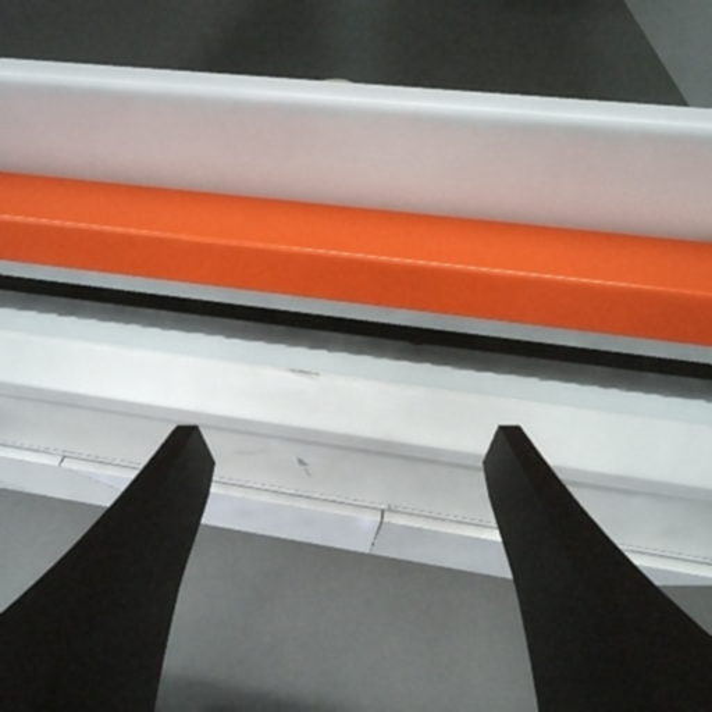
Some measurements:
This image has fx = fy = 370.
the cabinet door located at [466, 538] camera depth - 41.4 cm.
estimated depth of the point at [413, 123] - 10.6 cm.
estimated 3D distance, the point at [326, 378] to the point at [499, 398] - 9.0 cm.
camera range to the point at [246, 558] - 91.8 cm.
the point at [232, 644] distance from lens - 83.0 cm.
